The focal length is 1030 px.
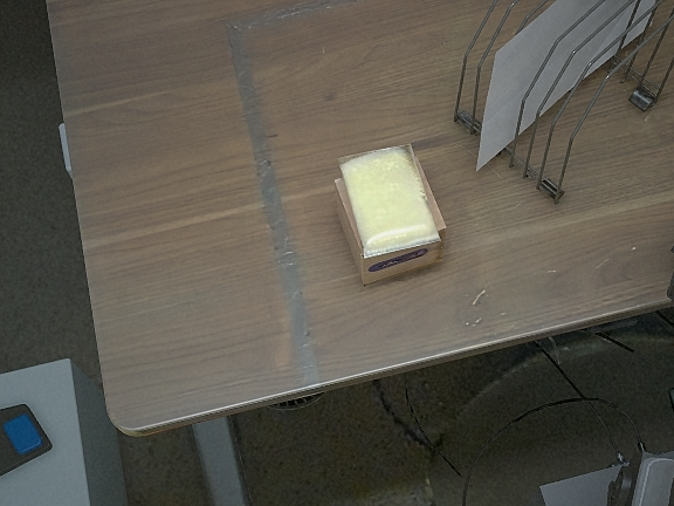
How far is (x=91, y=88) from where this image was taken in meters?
1.222

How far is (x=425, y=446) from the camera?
6.259 feet

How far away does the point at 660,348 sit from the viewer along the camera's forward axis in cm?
195.9

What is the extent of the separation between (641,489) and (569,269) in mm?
309

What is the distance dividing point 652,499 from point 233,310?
0.476 meters

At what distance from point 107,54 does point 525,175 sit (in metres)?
0.520

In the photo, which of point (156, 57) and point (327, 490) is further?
point (327, 490)

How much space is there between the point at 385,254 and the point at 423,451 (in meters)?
0.940

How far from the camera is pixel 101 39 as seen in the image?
1248mm

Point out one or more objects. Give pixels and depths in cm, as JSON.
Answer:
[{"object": "dark wire file holder", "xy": [556, 195], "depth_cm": 110.6}]

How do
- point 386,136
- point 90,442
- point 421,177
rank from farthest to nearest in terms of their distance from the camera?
point 90,442, point 386,136, point 421,177

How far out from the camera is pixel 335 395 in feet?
6.409

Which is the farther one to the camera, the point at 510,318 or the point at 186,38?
the point at 186,38

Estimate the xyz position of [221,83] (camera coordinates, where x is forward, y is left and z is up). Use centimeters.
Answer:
(121.5, 13.6, 20.0)

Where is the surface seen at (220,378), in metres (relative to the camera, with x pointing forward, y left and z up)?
(1.075, 0.122, -0.132)

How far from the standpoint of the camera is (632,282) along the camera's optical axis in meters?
1.094

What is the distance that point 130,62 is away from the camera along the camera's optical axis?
4.046 feet

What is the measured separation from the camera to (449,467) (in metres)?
1.891
